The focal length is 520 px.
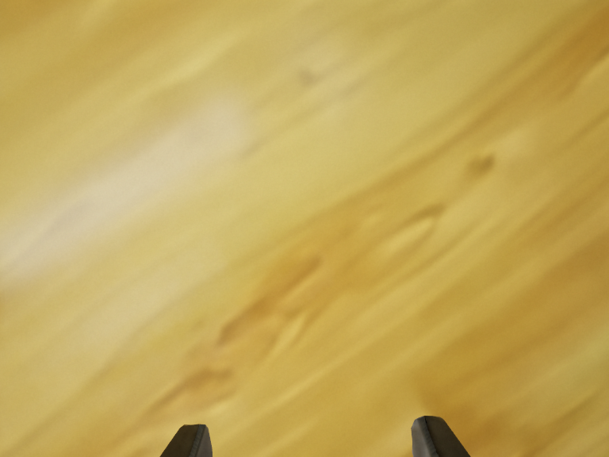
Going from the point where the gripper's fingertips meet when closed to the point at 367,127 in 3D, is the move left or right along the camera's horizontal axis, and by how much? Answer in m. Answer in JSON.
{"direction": "right", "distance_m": 0.025}

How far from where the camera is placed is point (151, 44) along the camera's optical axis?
0.692ft

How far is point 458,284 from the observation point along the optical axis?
215 millimetres

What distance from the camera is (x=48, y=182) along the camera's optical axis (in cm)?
21.0

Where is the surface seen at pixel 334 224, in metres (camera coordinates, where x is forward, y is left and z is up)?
(0.213, -0.012, 0.002)

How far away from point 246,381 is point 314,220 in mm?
71

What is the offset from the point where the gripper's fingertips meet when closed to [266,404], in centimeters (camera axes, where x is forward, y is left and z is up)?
(11.4, 1.7, -3.2)

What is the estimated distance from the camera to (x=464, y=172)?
21.4cm

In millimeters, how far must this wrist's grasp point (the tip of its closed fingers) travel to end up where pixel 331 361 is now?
116

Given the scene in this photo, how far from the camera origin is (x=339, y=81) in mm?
213

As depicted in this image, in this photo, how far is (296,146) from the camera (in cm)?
21.3

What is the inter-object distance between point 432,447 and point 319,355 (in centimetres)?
13.0

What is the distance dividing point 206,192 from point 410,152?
3.34 inches

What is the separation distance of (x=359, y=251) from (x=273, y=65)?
84 mm

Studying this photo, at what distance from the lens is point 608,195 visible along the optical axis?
0.707 ft

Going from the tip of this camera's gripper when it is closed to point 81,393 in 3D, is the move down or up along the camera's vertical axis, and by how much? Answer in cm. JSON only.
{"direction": "down", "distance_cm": 2.7}

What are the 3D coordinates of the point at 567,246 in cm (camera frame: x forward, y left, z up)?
(21.5, -10.9, -0.7)

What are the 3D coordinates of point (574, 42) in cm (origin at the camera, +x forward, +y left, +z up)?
(21.5, -11.1, 7.7)

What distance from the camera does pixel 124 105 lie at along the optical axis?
211mm

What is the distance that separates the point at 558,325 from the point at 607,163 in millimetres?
70

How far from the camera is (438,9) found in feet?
0.70

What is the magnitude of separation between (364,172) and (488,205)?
5.3 centimetres
